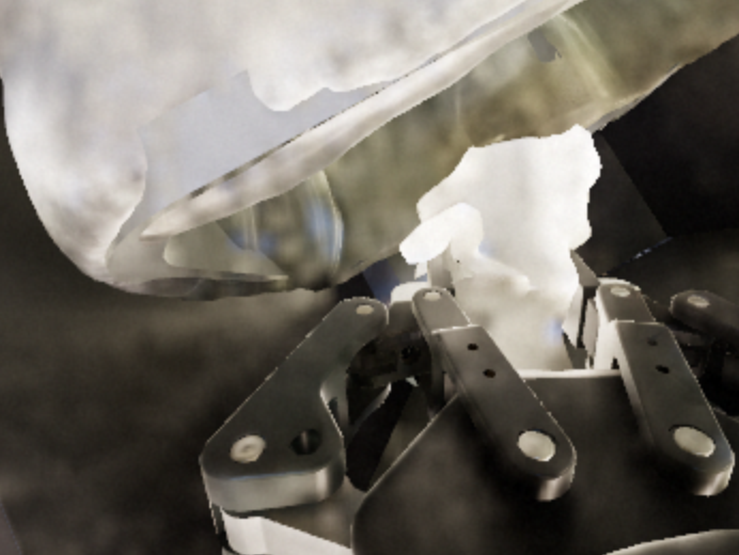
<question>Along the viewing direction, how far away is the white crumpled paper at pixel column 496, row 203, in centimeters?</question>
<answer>14.7</answer>
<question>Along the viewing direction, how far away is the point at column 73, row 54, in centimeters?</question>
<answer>14.5</answer>
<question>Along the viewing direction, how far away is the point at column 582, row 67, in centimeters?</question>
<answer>42.6</answer>
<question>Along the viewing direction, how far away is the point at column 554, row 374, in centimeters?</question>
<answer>9.9</answer>
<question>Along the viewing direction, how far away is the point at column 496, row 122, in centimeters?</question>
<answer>46.0</answer>
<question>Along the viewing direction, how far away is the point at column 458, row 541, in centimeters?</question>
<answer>6.9</answer>
